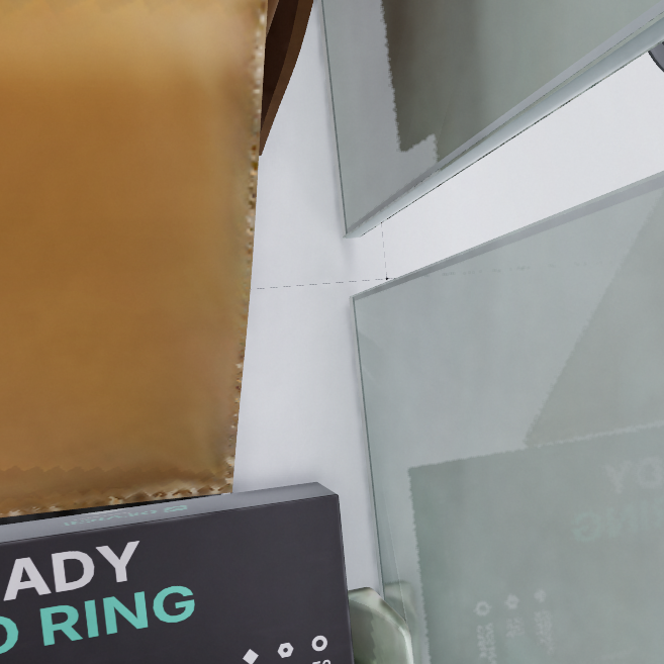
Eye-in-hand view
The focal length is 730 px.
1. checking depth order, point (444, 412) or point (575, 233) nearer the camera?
Point (575, 233).
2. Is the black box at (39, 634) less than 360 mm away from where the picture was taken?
Yes.
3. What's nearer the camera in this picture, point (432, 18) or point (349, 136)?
Point (432, 18).
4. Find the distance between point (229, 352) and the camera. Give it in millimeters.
233 mm.
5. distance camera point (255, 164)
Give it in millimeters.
183 mm.
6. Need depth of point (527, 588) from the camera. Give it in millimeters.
200 mm.
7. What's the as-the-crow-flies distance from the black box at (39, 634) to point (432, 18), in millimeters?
262 mm.
